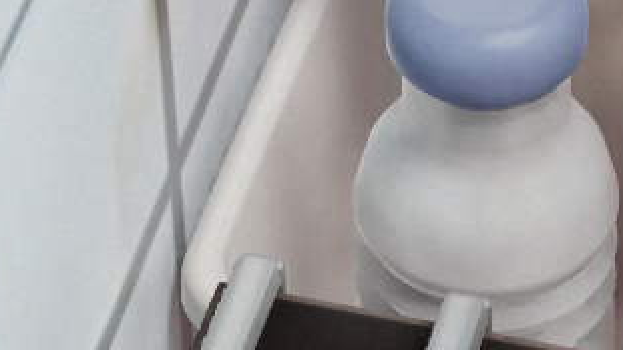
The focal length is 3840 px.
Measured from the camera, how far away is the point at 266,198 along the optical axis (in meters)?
0.774

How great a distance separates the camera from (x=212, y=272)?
74.2 centimetres

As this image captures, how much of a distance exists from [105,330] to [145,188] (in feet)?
0.099

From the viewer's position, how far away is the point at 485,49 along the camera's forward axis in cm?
70.3

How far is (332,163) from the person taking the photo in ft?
2.706

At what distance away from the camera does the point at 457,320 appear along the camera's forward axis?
696mm

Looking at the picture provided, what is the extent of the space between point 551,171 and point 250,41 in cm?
8.8

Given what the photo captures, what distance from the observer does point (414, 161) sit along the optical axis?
0.730m

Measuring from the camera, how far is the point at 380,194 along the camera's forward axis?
2.414 ft

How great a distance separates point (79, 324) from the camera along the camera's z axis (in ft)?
2.259

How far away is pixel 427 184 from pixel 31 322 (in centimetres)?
10.3

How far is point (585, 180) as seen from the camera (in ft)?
2.406

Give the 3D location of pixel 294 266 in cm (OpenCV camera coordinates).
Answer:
(-0.4, 1.9, 80.6)

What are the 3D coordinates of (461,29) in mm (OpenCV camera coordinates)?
(28, -27, 705)

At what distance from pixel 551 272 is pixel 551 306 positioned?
11 mm

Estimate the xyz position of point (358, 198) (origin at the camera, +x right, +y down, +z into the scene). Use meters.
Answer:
(0.009, 0.004, 0.746)
